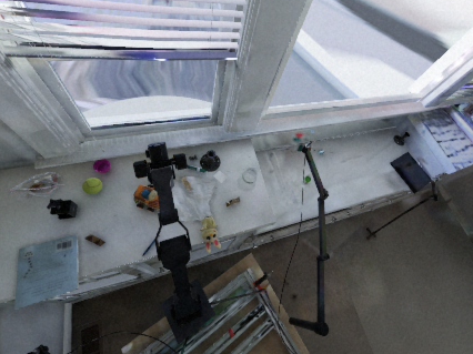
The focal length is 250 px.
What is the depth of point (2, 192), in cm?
91.3
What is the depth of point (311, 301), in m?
1.970
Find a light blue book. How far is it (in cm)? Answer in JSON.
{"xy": [42, 266], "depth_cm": 82.8}
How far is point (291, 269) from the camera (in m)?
2.052
